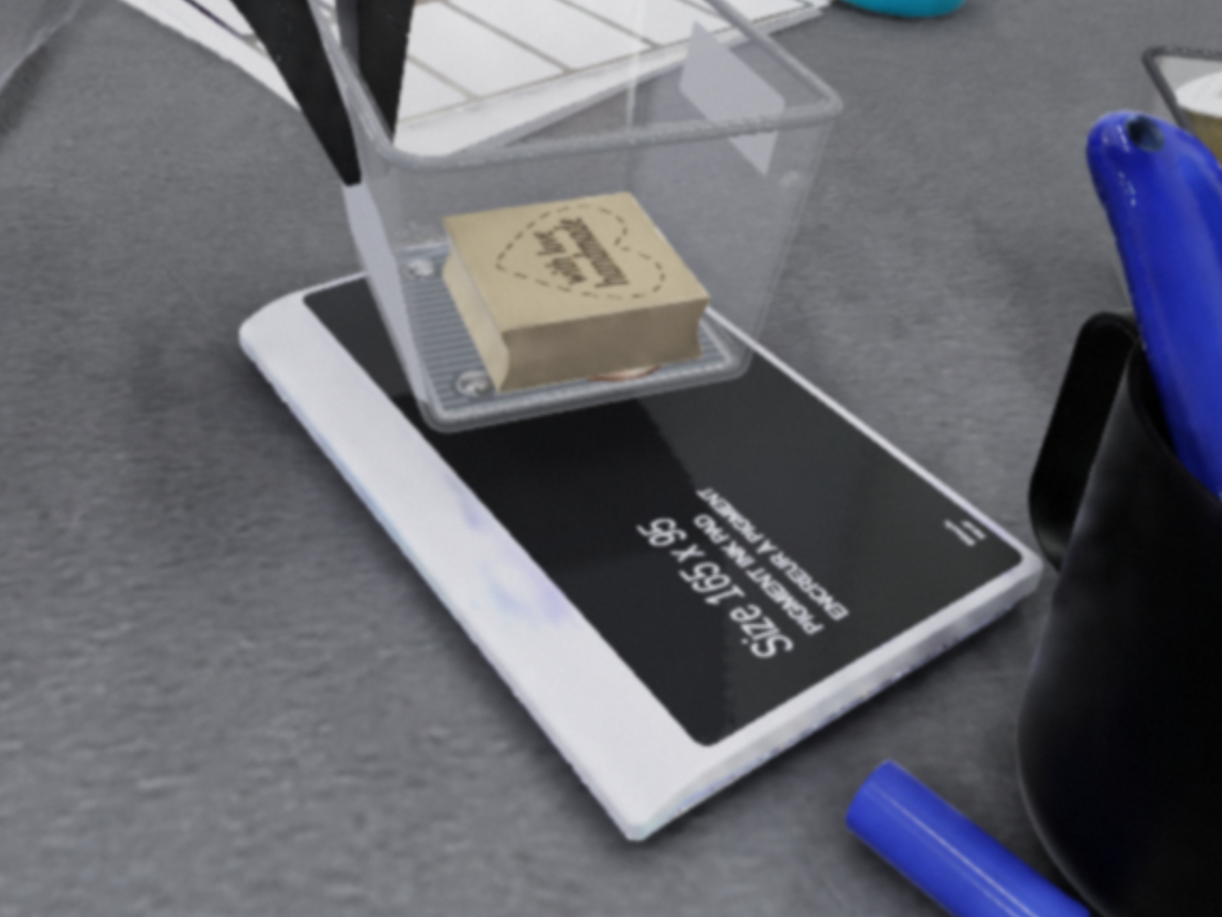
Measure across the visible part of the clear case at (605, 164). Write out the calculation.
Physical size ≈ 11.4 cm
Endpoints: (348, 212), (832, 122)
Size in pixels = √((832 − 348)² + (212 − 122)²) = 492 px
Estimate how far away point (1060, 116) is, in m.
0.560
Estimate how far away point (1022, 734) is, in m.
0.259
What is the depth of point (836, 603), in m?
0.290
